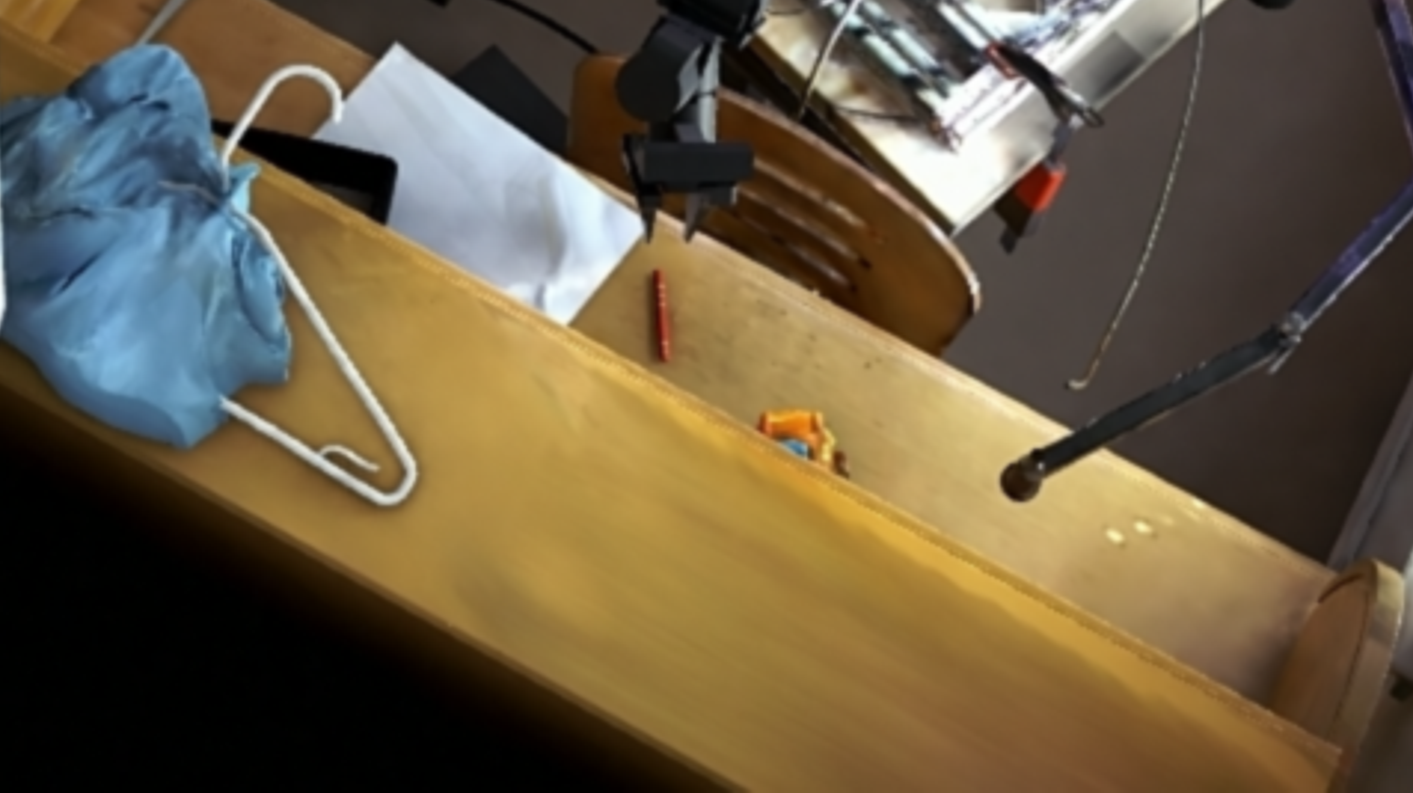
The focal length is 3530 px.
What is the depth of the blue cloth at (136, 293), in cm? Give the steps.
Real size ~ 27.3 cm
Edge pixels: (87, 68), (170, 445)
Apparent size = sqrt((170 - 87)**2 + (445 - 68)**2) = 386 px
Depth = focal length * real size / apparent size = 3530 * 27.3 / 386 = 249.7 cm
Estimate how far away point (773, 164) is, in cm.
313.3
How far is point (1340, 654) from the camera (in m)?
2.746
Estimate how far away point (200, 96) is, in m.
2.513
